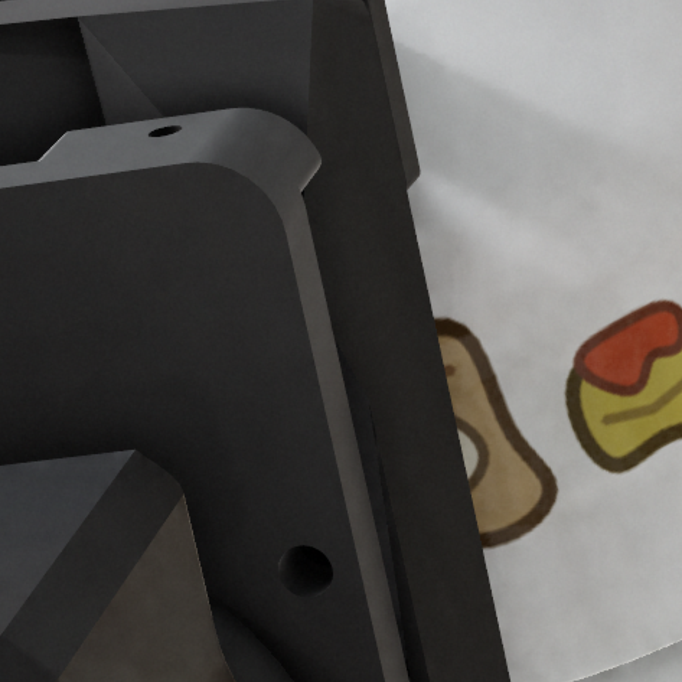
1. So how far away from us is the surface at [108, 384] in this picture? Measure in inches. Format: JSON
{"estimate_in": 11.5}
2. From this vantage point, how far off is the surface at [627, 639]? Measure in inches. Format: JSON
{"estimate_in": 15.7}
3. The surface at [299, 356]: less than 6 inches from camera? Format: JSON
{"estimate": false}
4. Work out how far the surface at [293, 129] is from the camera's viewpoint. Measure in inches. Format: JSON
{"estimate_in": 11.6}
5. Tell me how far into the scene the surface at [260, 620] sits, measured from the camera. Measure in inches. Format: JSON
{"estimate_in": 11.6}
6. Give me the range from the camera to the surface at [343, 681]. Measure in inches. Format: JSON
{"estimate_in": 11.6}
